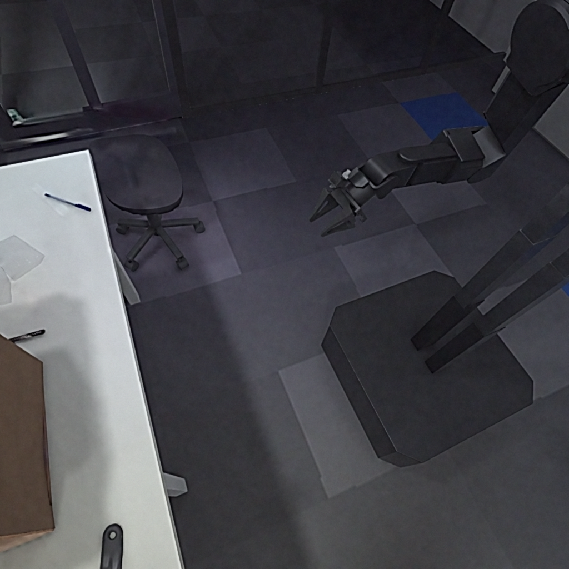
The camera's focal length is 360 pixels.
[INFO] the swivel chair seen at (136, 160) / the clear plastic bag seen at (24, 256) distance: 2.3 ft
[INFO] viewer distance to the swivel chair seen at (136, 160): 4.7 ft
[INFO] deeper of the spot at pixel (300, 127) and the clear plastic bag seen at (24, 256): the spot at pixel (300, 127)
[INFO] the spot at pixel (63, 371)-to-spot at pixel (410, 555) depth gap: 1.6 ft
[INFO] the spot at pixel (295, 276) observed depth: 5.9 ft
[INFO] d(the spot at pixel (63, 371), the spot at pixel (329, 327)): 3.0 ft
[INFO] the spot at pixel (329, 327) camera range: 4.6 ft
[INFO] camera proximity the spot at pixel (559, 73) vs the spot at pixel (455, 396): the spot at pixel (559, 73)
